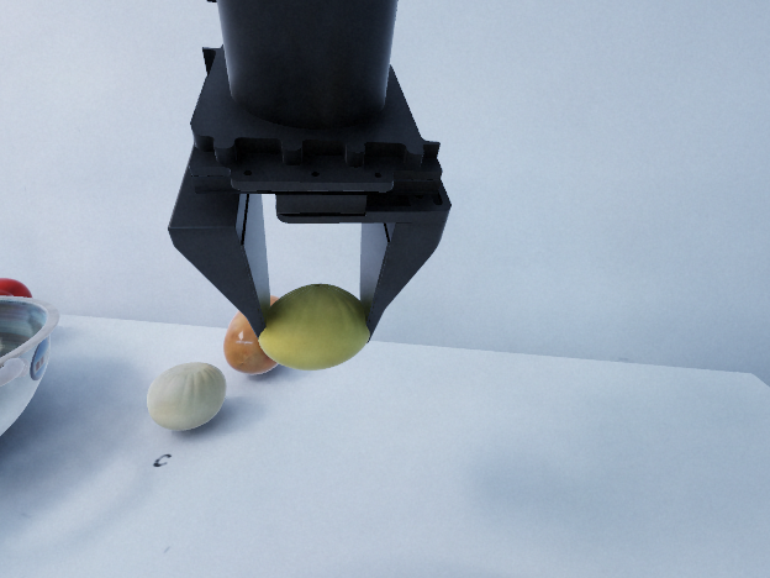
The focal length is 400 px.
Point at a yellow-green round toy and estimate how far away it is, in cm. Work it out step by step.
Pixel: (327, 340)
Opposite edges: (259, 342), (363, 314)
Size in the image = sqrt((363 - 259)^2 + (342 - 314)^2) = 108 px
Real size ≈ 4.7 cm
Depth = focal length * real size / size in the image = 400 * 4.7 / 108 = 17.4 cm
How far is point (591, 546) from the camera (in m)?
0.200
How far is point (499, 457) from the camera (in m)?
0.261
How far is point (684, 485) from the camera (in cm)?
23.6
